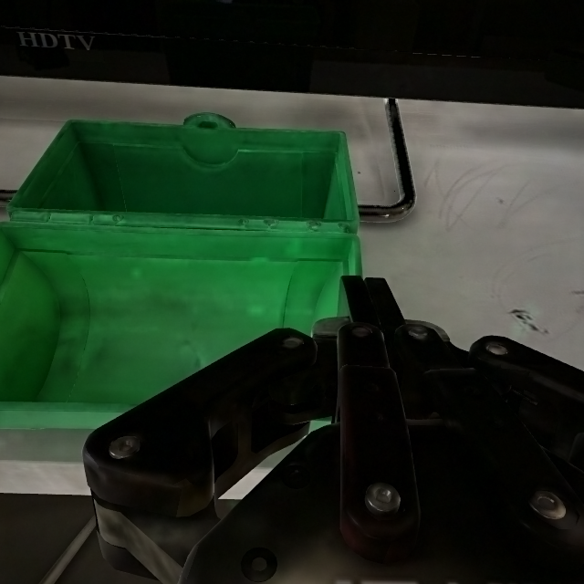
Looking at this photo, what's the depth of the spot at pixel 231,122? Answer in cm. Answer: about 24.1 cm
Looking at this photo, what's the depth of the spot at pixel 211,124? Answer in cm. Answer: about 24.3 cm
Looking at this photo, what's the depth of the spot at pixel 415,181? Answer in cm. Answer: about 33.6 cm
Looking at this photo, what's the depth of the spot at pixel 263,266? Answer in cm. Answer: about 19.6 cm
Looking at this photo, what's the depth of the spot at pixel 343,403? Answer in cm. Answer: about 9.2 cm
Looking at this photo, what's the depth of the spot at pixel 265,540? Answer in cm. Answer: about 7.2 cm
